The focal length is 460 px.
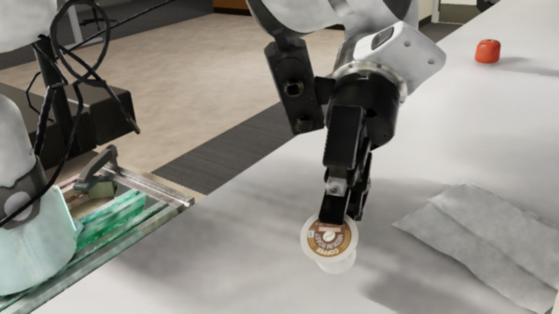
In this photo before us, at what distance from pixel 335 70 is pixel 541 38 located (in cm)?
97.3

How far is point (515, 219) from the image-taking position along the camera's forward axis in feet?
1.673

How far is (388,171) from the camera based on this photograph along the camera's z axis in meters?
0.643

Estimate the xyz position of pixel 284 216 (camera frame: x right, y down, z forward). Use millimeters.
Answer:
(7, 72, 561)

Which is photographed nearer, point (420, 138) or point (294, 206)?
point (294, 206)

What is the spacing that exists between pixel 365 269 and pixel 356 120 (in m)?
0.158

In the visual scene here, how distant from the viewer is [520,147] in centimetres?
68.6

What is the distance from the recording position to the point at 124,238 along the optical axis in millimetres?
685

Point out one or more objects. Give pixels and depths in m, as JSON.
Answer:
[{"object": "red toy fruit", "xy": [487, 53], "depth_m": 1.038}, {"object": "serviette", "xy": [491, 242], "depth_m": 0.489}]

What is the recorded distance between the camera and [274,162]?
2.248 ft

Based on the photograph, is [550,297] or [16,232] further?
[16,232]

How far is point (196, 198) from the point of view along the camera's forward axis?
2.783ft

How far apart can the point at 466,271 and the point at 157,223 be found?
1.514 feet

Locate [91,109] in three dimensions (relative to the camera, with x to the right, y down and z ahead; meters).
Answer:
(-0.407, -0.103, 1.006)

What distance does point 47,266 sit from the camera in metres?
0.603

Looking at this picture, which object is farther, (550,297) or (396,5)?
(396,5)

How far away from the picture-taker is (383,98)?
1.550ft

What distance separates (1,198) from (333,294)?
15.66 inches
